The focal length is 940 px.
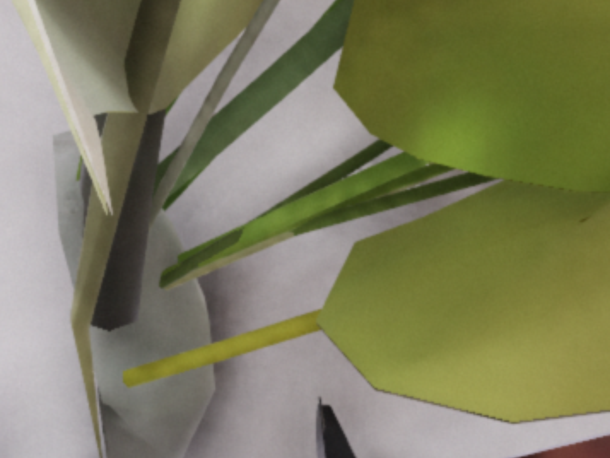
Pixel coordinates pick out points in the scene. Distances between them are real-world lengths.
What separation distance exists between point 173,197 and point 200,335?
0.019m

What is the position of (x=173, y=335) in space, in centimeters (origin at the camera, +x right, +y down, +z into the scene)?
(-1.7, 1.4, 12.1)

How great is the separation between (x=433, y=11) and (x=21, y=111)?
7.6 centimetres

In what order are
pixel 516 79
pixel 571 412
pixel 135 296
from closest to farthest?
pixel 571 412
pixel 516 79
pixel 135 296

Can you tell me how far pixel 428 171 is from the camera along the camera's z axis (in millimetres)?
119

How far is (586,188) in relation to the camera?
89mm

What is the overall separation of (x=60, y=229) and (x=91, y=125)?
0.050m

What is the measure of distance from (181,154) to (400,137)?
0.027m

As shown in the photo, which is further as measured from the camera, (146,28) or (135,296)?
(135,296)

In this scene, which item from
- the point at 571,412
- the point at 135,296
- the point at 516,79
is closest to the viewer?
the point at 571,412

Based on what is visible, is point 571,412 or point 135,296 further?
point 135,296

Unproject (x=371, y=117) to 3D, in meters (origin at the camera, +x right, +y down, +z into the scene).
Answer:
(0.007, -0.012, 0.098)

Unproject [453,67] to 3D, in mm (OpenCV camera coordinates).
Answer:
(15, -16, 95)

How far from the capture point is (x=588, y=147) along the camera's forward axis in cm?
9.0

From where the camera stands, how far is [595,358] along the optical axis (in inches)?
2.82

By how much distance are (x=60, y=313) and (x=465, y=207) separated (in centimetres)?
7.6

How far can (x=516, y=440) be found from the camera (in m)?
0.151

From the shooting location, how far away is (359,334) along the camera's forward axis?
0.264 feet

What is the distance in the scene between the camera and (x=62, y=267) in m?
0.144

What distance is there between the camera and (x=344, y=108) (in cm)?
14.8

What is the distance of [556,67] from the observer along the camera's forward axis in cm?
9.2

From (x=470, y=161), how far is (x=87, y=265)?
0.041m
